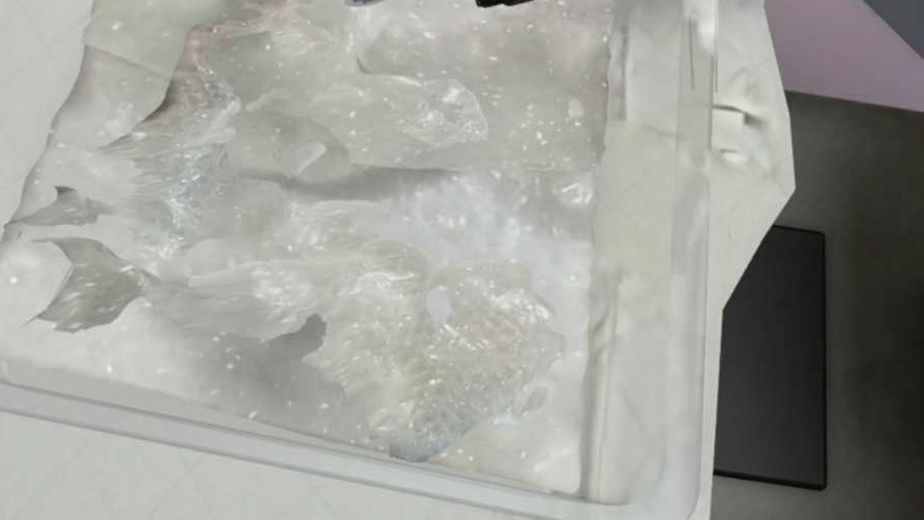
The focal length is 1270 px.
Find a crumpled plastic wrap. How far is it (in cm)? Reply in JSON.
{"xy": [327, 159], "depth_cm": 70.9}
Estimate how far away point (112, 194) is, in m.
0.681
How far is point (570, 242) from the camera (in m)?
0.705
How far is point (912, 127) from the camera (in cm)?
103.7
